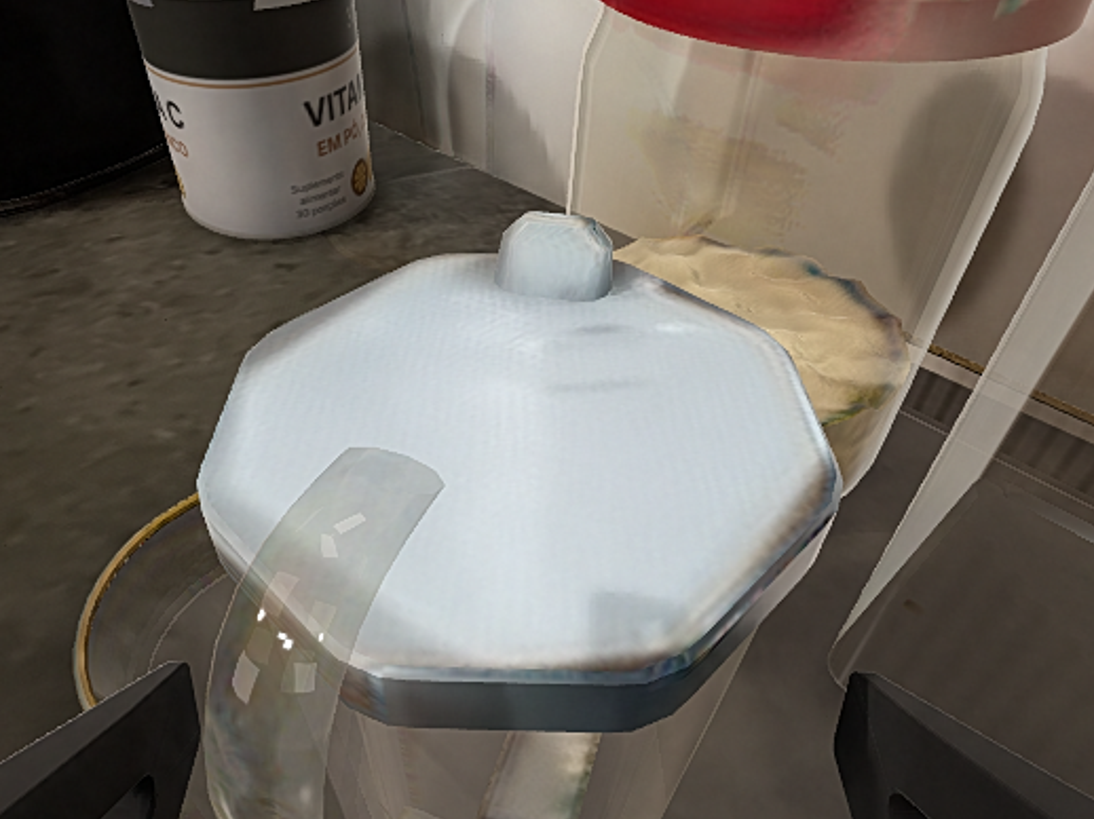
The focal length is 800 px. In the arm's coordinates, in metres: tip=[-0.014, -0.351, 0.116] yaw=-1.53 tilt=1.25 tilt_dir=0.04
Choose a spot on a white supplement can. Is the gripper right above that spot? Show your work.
White supplement can: pixel (296, 125)
Spot straight below the gripper: below the picture
Gap right in the picture ≈ -0.086 m
Gap up in the picture ≈ 0.267 m
Picture right, in the arm's axes = (cos(yaw), sin(yaw)) = (cos(-1.53), sin(-1.53)) = (0.041, -0.999)
Picture up, in the arm's axes = (-sin(yaw), cos(yaw)) = (0.999, 0.041)
Move = gap right * picture right + gap up * picture up = -0.086 * (0.041, -0.999) + 0.267 * (0.999, 0.041) = (0.263, 0.097) m
Target = tip + move = (-0.014, -0.351) + (0.263, 0.097) = (0.249, -0.254) m
Length of the move = sqrt(0.263^2 + 0.097^2) = 0.280 m
Lined up (within 0.02 m)? 0.280 >= 0.02, so no
